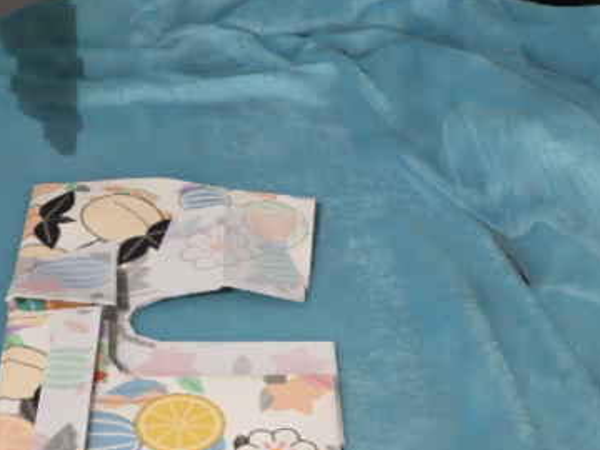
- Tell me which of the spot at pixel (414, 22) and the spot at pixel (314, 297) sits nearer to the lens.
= spot at pixel (314, 297)
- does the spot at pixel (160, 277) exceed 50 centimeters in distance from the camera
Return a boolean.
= True
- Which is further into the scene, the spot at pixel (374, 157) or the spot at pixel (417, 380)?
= spot at pixel (374, 157)
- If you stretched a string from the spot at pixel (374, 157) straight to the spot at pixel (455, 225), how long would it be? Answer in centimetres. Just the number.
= 10
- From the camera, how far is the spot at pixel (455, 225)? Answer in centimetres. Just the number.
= 110
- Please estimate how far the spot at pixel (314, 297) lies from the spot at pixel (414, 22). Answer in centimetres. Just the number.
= 31
